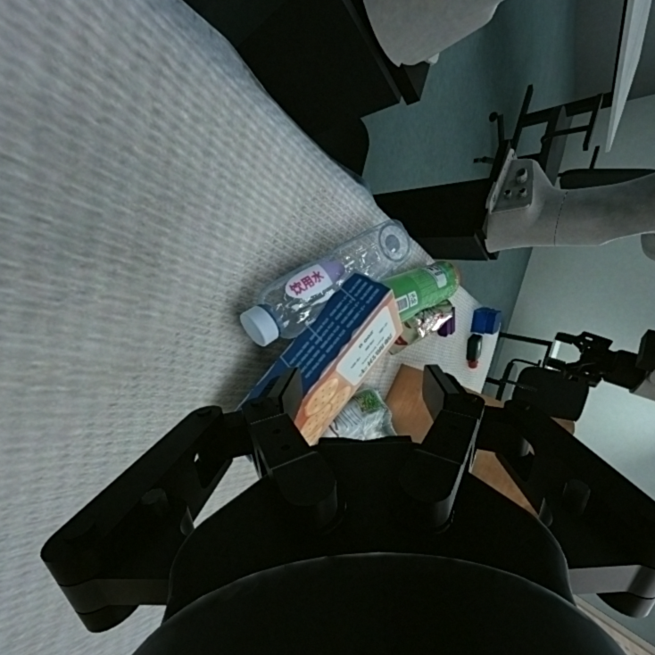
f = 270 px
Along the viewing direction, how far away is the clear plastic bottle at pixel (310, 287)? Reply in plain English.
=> Somewhere near 26.2cm.
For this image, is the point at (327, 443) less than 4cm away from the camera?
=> No
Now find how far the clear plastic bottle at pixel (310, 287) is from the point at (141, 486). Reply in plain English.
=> About 20.7cm.
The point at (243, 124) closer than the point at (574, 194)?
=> Yes
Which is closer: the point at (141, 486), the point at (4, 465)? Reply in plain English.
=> It's the point at (141, 486).
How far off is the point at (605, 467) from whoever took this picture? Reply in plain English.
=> Depth: 5.9cm.
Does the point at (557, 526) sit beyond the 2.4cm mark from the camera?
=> Yes
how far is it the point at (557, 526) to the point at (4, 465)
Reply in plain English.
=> They're about 29.7cm apart.
